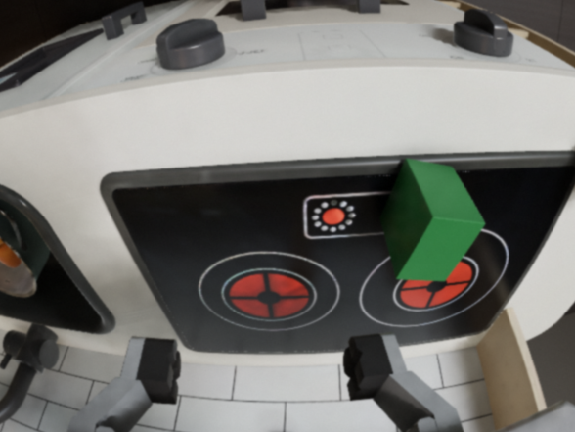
How far in the gripper's pointing direction does the green block at x=435, y=205 lie beyond the fingertips? Reply in plain English.
Answer: 3.2 centimeters from the fingertips.
Going 10 centimeters along the direction the fingers point: short of the control knob at x=186, y=37 still?
Answer: Yes.
I'm teleoperating. How do I nudge the gripper in its own frame to get to the spot at pixel x=152, y=147? Reply in plain English.
Answer: 4.9 centimeters to the left, 3.7 centimeters up and 7.8 centimeters forward in the gripper frame.
would 20 centimeters of forward travel leave the gripper short of the spot at pixel x=100, y=251
Answer: No.
After a 14 centimeters push forward along its pointing axis, is the end effector still shy of the spot at pixel x=123, y=258?
Answer: No.
Quick one: in the hand's frame, is the green block at x=435, y=205 up or down from the tool line, and how far? Reply in plain English.
Answer: Approximately 3.5 centimeters up.
how far sideways is the green block at x=435, y=205 from the tool tip
Reply in plain English.
Answer: 6.5 centimeters to the right.
